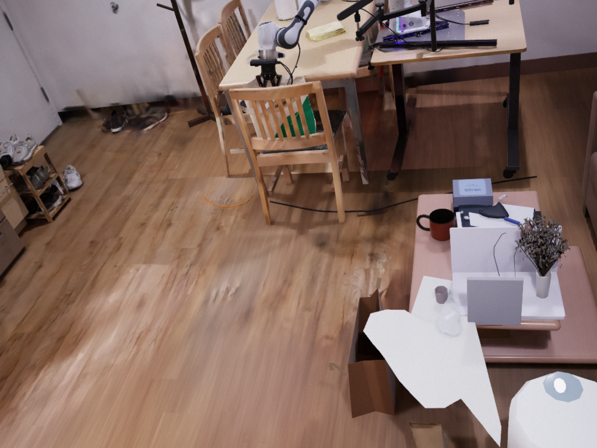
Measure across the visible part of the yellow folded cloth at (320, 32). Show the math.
Physical span: about 22.1 cm
Edges: (307, 37), (342, 26)
Span in the image = sqrt((342 - 307)^2 + (37 - 26)^2) = 37 px
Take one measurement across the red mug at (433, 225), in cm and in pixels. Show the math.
Physical span: about 15.1 cm
Edges: (418, 225), (454, 225)
Span in the image = 454 - 418 = 36 px
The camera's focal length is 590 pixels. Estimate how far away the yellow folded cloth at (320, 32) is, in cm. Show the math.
Depth = focal length * physical span / span in the image = 590 * 22.1 / 37 = 352.4 cm
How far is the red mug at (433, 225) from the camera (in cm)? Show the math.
Depth = focal length * physical span / span in the image = 590 * 15.1 / 36 = 247.5 cm
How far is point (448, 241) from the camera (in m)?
2.340
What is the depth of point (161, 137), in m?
4.562
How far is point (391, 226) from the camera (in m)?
3.186
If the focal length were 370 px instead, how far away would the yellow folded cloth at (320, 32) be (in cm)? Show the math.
Depth = focal length * physical span / span in the image = 370 * 22.1 / 37 = 221.0 cm
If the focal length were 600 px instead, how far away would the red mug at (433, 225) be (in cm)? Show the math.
Depth = focal length * physical span / span in the image = 600 * 15.1 / 36 = 251.7 cm
